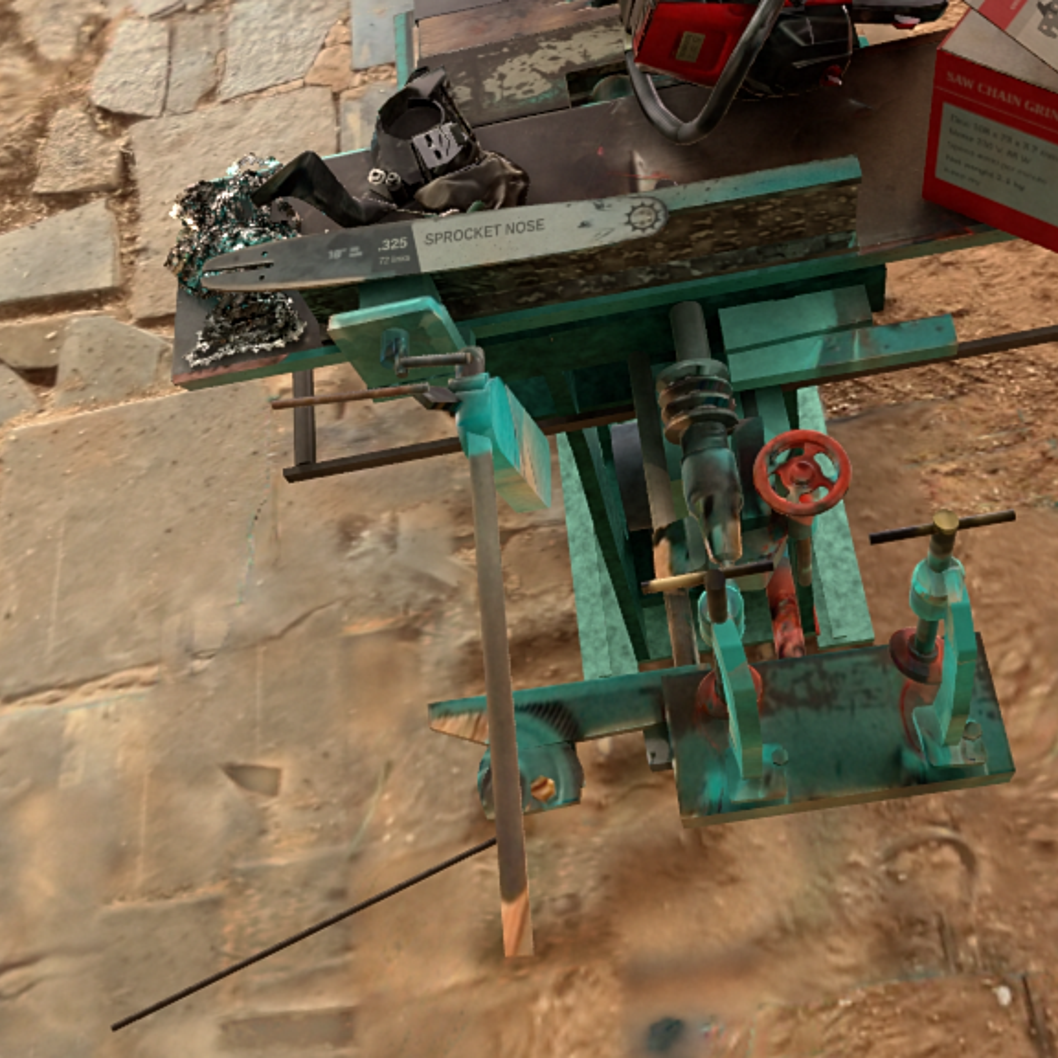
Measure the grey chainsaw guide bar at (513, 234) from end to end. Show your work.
Actual size ≈ 44.8 cm
Opposite edges: (272, 266), (668, 214)
Apparent size = √((668 - 272)² + (266 - 214)²) = 399 px
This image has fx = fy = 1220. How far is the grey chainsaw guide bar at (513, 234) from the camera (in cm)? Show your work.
Depth = focal length × actual size / apparent size = 1220 × 44.8 / 399 = 137.0 cm
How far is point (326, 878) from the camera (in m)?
2.13
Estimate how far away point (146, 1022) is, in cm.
207.1
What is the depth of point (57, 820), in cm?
225.7
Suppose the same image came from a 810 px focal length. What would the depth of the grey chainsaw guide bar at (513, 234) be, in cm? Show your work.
Depth = focal length × actual size / apparent size = 810 × 44.8 / 399 = 90.9 cm
